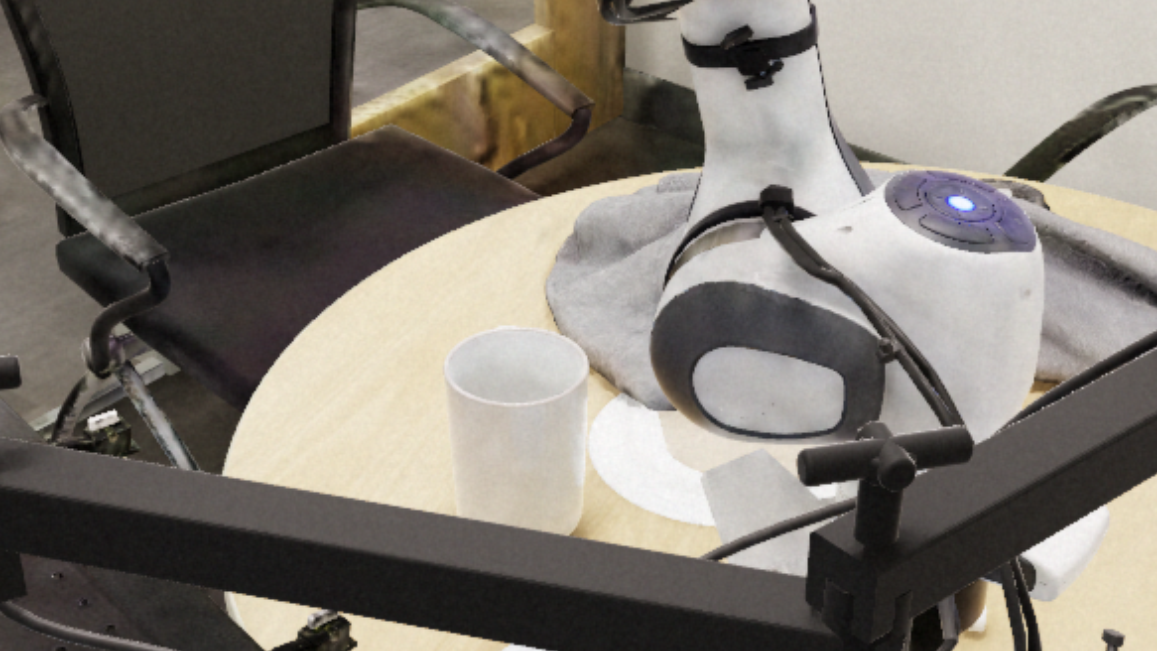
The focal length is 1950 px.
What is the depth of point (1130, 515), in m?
1.29
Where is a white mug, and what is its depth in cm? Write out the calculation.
Position in the image: (493, 447)
Opposite edges: (448, 427), (584, 432)
Span in the image = √((584 - 448)² + (432 - 427)²) = 136 px
Actual span ≈ 8.4 cm
Distance from the camera = focal length × actual span / span in the image = 1950 × 8.4 / 136 = 120.4 cm
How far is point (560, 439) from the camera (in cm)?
119.2
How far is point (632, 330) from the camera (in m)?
1.42
